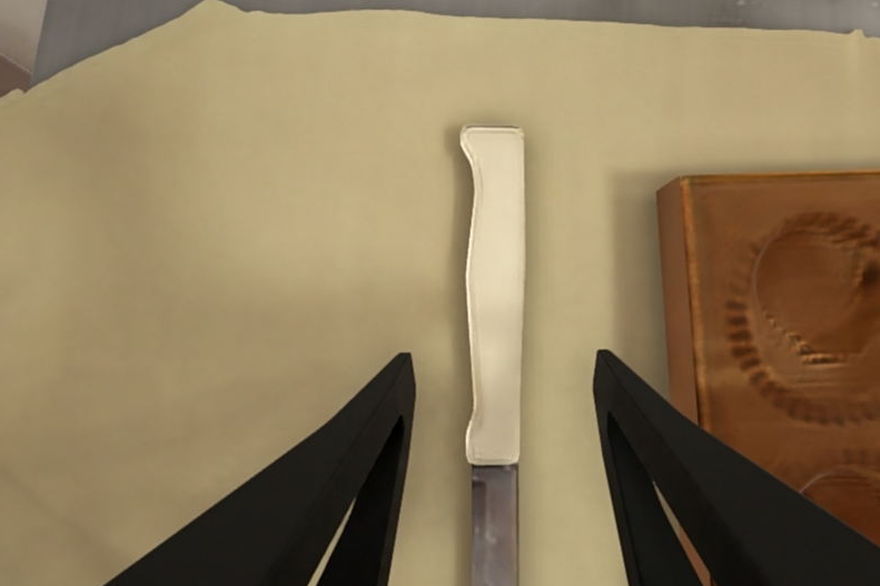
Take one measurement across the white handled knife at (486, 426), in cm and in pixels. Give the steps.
Real span ~ 1.5 cm
Opposite edges: (468, 427), (519, 426)
Apparent span = sqrt((519 - 468)**2 + (427 - 426)**2) = 51 px
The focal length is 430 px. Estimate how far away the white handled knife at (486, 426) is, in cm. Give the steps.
Distance = focal length * real span / apparent span = 430 * 1.5 / 51 = 12.6 cm
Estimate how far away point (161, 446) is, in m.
0.136
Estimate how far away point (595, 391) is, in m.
0.110
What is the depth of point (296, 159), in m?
0.147
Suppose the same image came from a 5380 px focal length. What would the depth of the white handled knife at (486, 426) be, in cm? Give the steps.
Distance = focal length * real span / apparent span = 5380 * 1.5 / 51 = 158.2 cm
